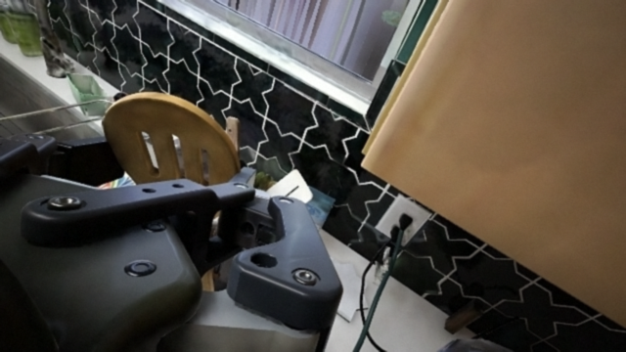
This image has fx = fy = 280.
Give an estimate of the distance between point (252, 131) and point (493, 4). [cm] Round it. Return JSON.
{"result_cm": 61}
farther from camera: the wooden spoon seen at (158, 121) than point (332, 233)? Return JSON.
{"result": false}
How far is the brown block seen at (461, 317) from me, looking through this camera in cm? Round it. Return JSON.
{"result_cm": 60}
Say the depth of point (493, 4). [cm] Round it. Return JSON.
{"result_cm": 15}
